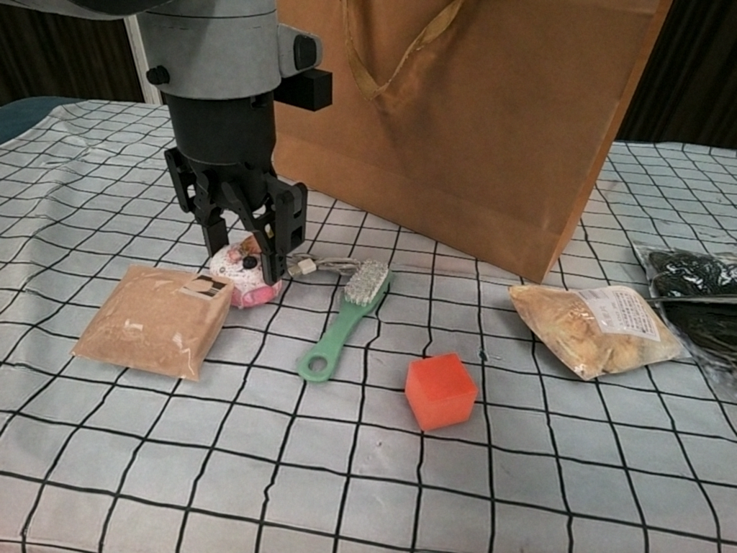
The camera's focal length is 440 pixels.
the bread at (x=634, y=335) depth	13.8 inches
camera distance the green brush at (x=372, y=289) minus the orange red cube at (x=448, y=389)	4.2 inches
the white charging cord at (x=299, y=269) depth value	17.6 inches
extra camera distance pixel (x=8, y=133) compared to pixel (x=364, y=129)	7.0 inches
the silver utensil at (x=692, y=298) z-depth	16.4 inches
